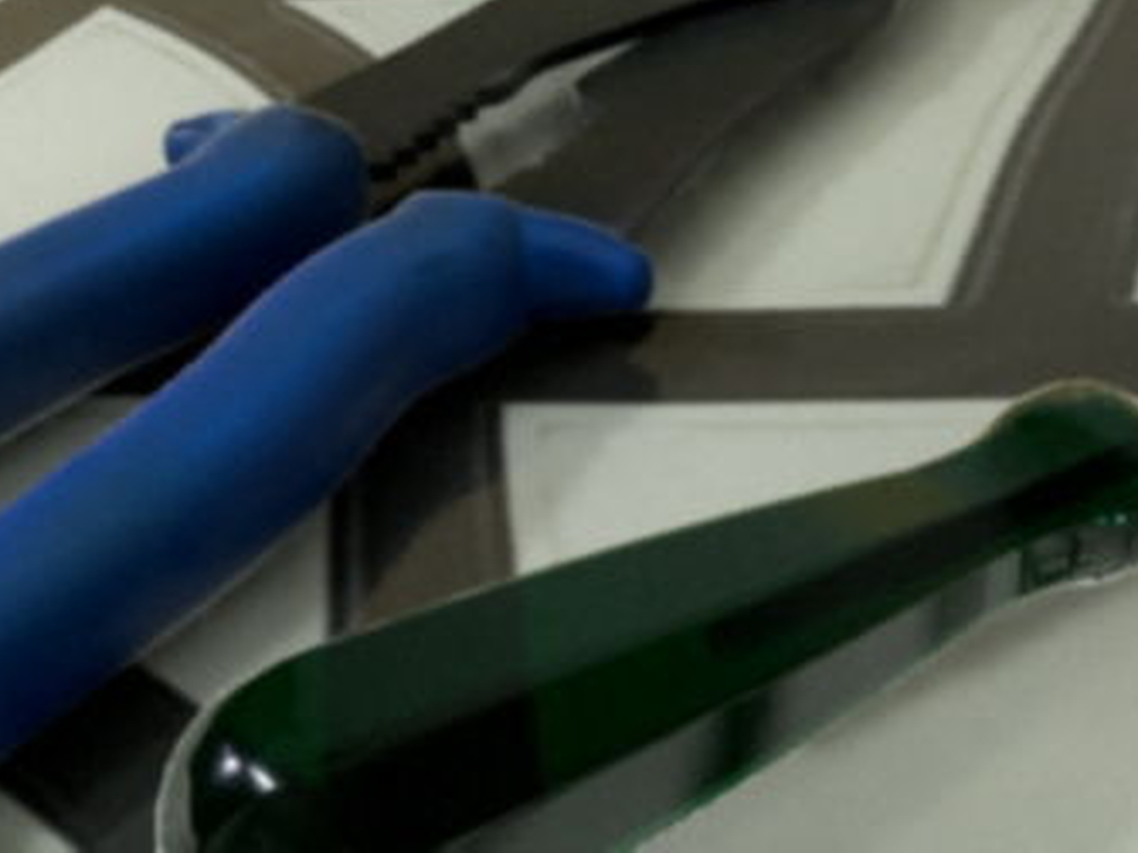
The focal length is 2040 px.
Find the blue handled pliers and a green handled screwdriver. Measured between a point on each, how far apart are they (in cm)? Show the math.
Blue handled pliers: at (236, 416), depth ≈ 20.1 cm
Green handled screwdriver: at (521, 749), depth ≈ 15.4 cm
Difference across the image ≈ 3.1 cm
Depth difference = 20.1 - 15.4 = 4.7 cm
Total distance = sqrt(difference across the image^2 + depth difference^2) = sqrt(3.1^2 + 4.7^2) = 5.6 cm
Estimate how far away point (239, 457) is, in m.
0.197
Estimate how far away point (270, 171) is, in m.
0.241
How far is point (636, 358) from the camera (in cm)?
23.0
